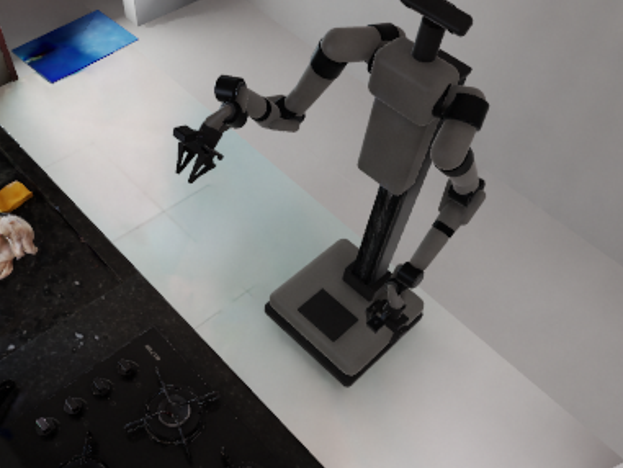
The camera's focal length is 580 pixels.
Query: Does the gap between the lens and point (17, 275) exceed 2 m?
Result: no
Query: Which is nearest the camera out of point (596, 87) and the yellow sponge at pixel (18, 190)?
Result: The closer one is the yellow sponge at pixel (18, 190).
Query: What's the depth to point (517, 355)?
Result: That's 2.51 m.
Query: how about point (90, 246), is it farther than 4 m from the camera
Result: no
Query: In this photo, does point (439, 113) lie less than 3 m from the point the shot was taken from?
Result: yes
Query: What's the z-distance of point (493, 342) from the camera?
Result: Approximately 2.53 m.
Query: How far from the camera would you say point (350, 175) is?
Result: Looks like 3.05 m.
